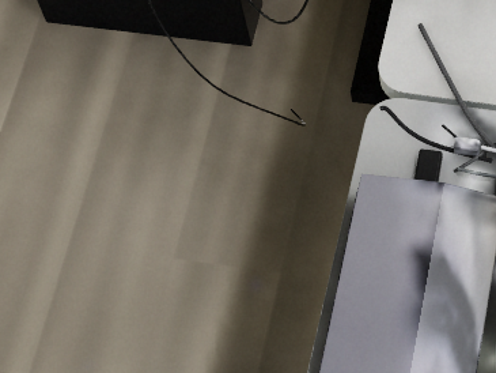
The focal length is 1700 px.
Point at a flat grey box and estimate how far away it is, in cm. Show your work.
Pixel: (389, 282)
Edges: (334, 303), (483, 327)
Apparent span = sqrt((483 - 334)**2 + (327 - 303)**2) = 151 px
Physical span ~ 14.7 cm
Depth = focal length * physical span / apparent span = 1700 * 14.7 / 151 = 165.5 cm
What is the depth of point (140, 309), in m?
2.517
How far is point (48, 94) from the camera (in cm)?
274.2
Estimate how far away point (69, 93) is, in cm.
274.0
